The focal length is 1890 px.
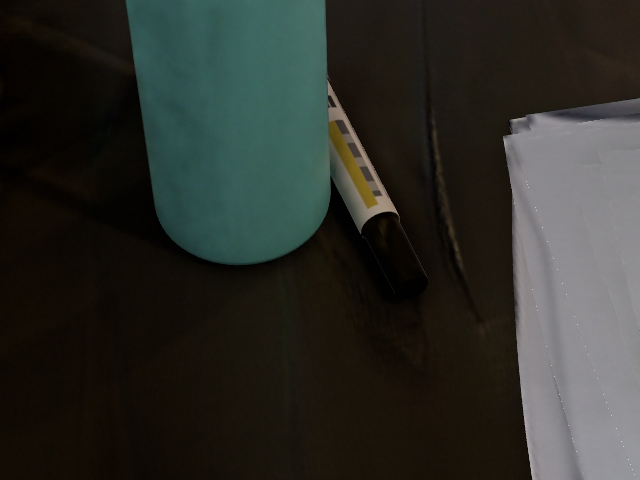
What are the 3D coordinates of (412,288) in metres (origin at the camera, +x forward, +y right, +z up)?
(0.708, 0.035, -0.018)

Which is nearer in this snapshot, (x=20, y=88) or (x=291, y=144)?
(x=291, y=144)

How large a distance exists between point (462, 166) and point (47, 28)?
0.192 meters

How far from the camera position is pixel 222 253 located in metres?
0.719

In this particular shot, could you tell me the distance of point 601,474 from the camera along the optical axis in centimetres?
65.2

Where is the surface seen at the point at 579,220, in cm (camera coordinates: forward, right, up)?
(72.8, 10.0, 0.8)

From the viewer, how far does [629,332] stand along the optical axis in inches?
27.26

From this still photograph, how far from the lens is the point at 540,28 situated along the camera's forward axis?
802mm

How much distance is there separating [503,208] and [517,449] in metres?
0.111

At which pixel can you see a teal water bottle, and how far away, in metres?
[266,70], 0.644 metres

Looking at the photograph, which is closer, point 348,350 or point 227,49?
point 227,49

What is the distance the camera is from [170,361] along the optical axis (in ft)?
2.298

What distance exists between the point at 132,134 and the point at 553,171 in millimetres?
171

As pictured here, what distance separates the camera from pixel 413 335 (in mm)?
705

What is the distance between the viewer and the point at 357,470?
2.195 ft

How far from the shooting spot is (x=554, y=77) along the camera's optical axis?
2.572ft

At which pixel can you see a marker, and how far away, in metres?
(381,214), 0.720 metres

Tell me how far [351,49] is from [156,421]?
19.8 cm
